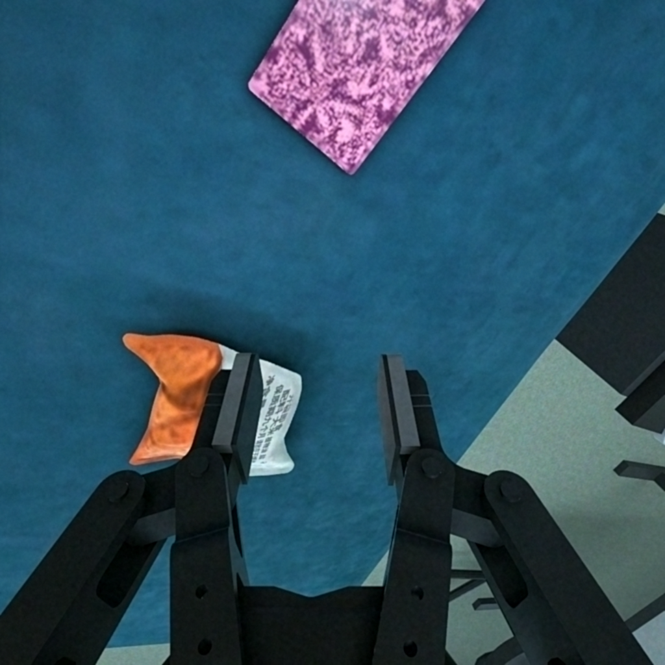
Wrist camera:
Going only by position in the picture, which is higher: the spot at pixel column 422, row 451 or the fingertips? The fingertips
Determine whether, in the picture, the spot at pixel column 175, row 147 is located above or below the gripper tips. Above
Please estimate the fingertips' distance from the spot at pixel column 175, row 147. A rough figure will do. 12cm
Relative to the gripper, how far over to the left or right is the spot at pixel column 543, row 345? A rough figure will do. Right 15cm
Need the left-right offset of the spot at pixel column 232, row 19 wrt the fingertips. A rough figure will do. Left 3cm
